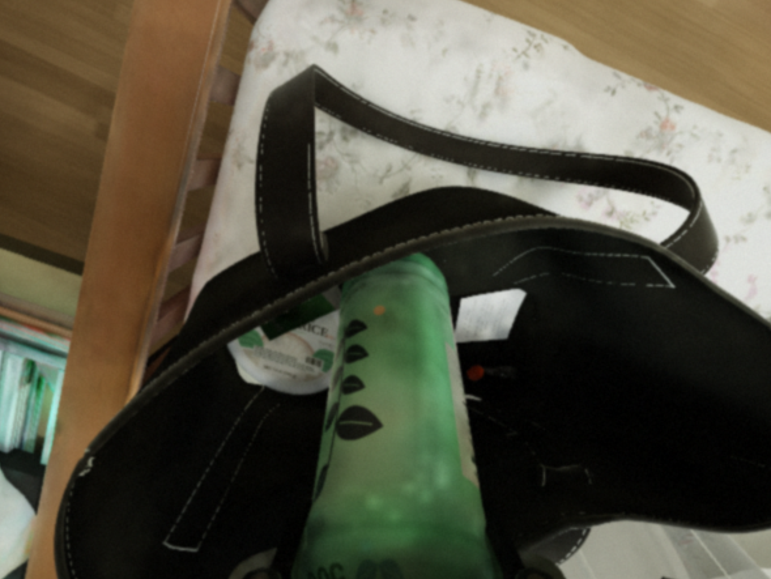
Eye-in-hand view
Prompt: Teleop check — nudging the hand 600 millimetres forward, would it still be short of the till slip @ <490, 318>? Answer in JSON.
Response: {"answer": false}

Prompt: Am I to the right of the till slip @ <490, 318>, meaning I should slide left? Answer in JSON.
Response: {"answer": false}

